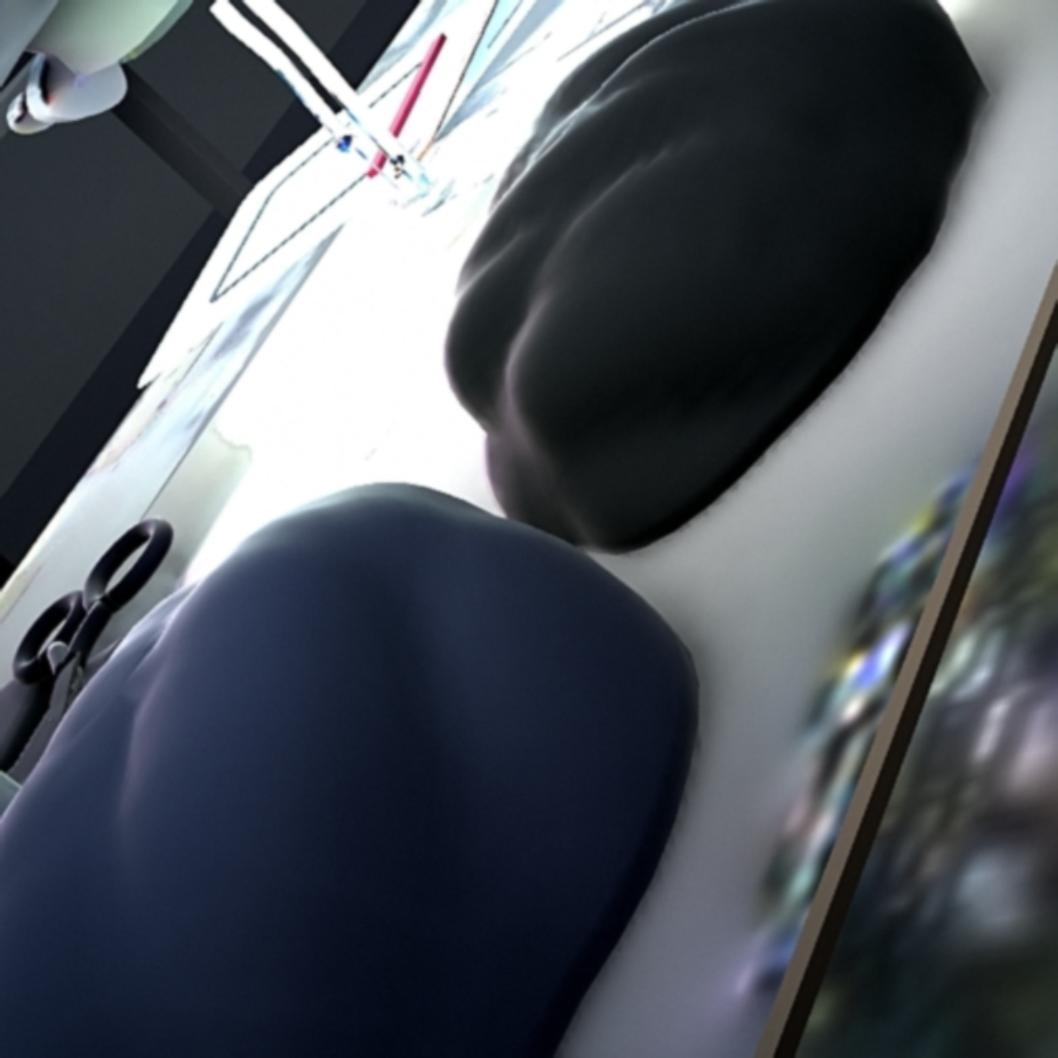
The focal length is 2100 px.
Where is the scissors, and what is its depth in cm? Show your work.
Position in the image: (75, 635)
Edge pixels: (41, 680), (142, 520)
Apparent size = √((142 − 41)² + (680 − 520)²) = 189 px
Physical size ≈ 6.4 cm
Distance from the camera = focal length × physical size / apparent size = 2100 × 6.4 / 189 = 71.1 cm
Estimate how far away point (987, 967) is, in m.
0.28
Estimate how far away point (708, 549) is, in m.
0.41
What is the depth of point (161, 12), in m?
0.70
